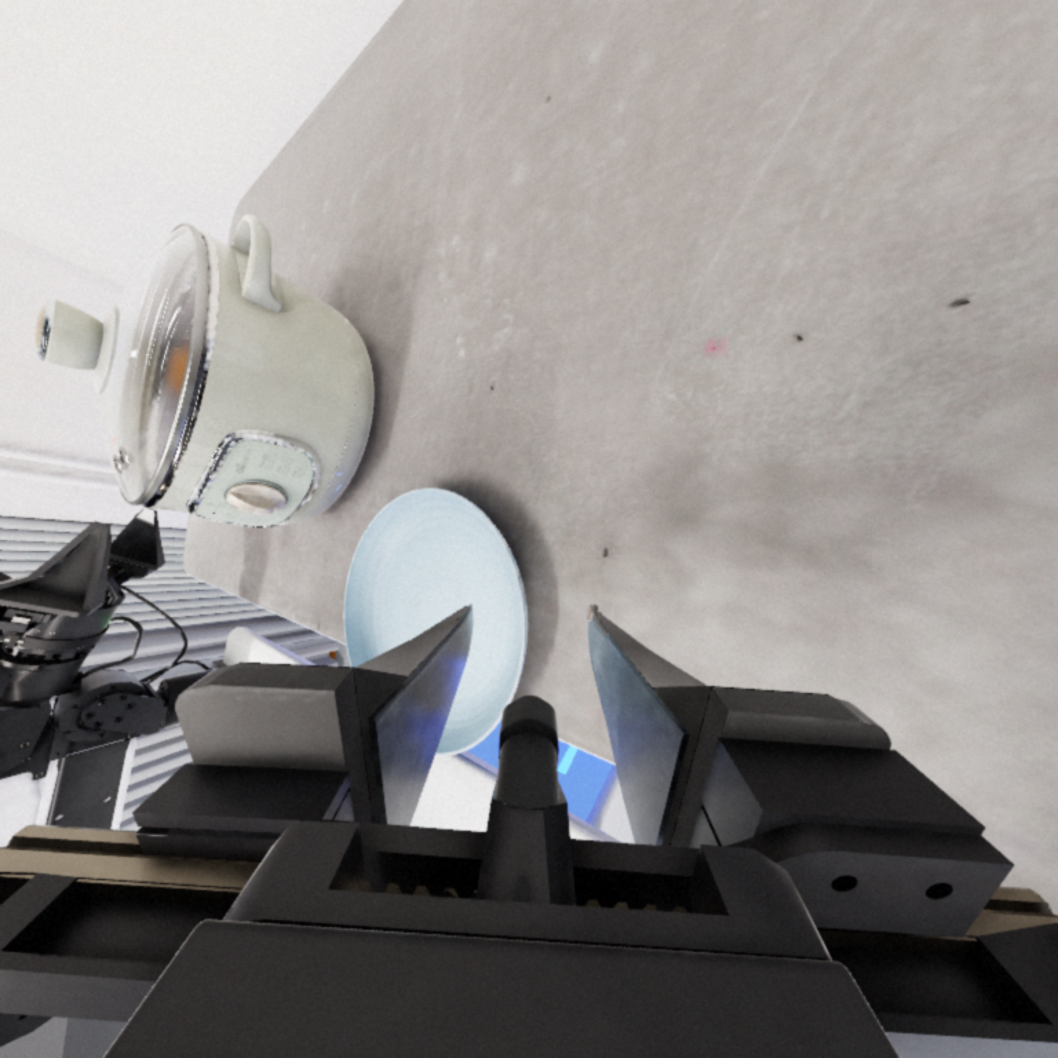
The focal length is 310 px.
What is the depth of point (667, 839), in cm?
6.6
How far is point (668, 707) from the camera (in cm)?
6.7
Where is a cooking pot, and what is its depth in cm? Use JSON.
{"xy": [265, 345], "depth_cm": 23.4}
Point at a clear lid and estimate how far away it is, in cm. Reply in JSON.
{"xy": [171, 316], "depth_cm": 21.0}
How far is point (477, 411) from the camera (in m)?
0.26
